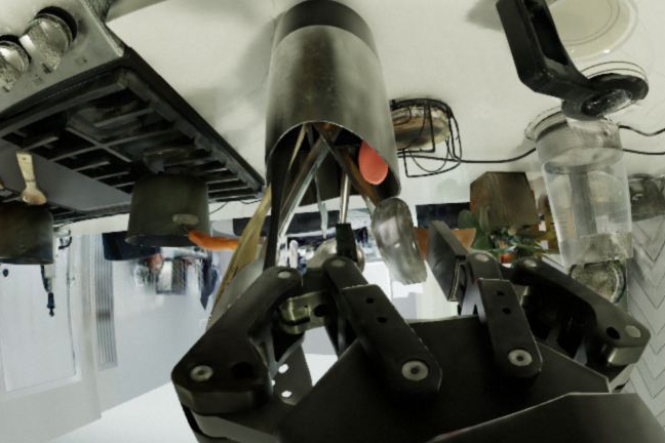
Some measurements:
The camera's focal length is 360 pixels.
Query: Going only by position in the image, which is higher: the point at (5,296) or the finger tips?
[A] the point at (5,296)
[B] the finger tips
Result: [B] the finger tips
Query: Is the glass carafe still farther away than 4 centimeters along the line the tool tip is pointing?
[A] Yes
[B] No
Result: [A] Yes
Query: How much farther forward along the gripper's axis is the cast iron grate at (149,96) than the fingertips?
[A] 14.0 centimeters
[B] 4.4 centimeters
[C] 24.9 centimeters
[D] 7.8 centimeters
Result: [C] 24.9 centimeters
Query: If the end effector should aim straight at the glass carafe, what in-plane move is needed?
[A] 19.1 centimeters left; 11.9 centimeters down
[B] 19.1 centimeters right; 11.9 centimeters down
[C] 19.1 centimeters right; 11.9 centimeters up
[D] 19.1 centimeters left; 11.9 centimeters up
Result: [C] 19.1 centimeters right; 11.9 centimeters up
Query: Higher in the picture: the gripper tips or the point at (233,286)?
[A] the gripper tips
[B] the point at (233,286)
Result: [A] the gripper tips
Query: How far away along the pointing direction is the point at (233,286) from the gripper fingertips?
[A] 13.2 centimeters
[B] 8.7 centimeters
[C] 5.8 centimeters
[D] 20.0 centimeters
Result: [C] 5.8 centimeters
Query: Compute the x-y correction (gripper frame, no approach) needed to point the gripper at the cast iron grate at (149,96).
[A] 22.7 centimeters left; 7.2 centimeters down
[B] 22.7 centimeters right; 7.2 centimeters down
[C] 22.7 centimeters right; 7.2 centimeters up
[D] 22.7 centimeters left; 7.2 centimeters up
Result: [D] 22.7 centimeters left; 7.2 centimeters up
